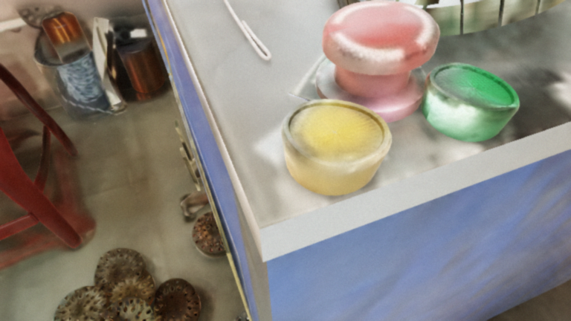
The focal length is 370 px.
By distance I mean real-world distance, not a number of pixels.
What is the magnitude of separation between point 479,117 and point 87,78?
1.282 metres

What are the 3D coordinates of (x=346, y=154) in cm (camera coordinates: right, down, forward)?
(1.8, -0.2, 10.9)

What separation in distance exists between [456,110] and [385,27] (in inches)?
1.43

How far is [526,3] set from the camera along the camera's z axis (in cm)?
13.6

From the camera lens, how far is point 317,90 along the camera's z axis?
0.146 metres

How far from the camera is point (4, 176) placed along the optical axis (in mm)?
769

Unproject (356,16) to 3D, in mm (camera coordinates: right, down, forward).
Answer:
(25, -51, 132)

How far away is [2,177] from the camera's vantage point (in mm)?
766

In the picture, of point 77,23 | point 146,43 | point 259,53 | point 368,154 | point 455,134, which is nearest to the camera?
point 368,154

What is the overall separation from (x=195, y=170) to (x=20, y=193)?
40.8 cm

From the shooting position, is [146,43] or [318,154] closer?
[318,154]

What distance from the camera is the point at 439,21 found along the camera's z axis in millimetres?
146

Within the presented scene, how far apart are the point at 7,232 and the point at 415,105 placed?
3.208 feet

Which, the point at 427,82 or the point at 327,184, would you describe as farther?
the point at 427,82

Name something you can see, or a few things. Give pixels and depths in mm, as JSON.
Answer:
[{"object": "red button", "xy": [372, 77], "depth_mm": 130}, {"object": "copper wire spool", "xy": [68, 36], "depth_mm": 1095}, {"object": "red stool", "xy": [36, 207], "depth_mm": 844}, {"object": "yellow button", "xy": [318, 158], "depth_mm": 108}, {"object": "green button", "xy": [450, 88], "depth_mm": 129}]

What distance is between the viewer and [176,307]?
82.4 centimetres

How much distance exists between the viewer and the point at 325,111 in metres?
0.122

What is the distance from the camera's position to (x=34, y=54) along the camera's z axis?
1147 millimetres
